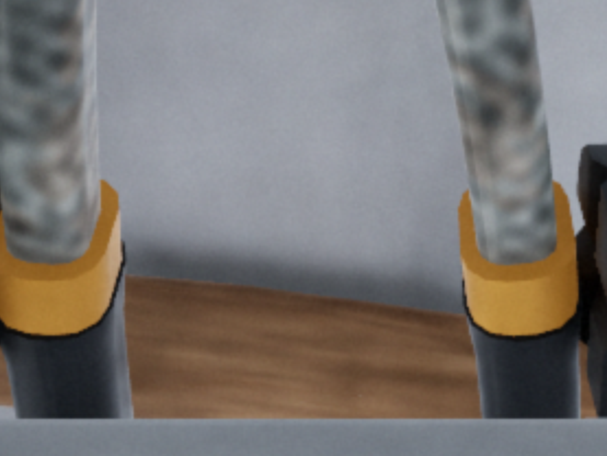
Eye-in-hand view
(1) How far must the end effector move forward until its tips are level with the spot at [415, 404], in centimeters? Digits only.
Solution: 5.5
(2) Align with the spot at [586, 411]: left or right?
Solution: right
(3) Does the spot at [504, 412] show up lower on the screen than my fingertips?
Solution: Yes.
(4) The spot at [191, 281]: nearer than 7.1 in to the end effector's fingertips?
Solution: Yes.
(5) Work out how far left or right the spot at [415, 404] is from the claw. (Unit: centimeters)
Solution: 1.1 right
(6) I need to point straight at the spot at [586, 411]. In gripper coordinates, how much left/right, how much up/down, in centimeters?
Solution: 3.9 right and 6.9 down
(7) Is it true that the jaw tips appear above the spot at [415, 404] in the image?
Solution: Yes.
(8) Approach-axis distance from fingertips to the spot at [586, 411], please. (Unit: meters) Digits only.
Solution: 0.057
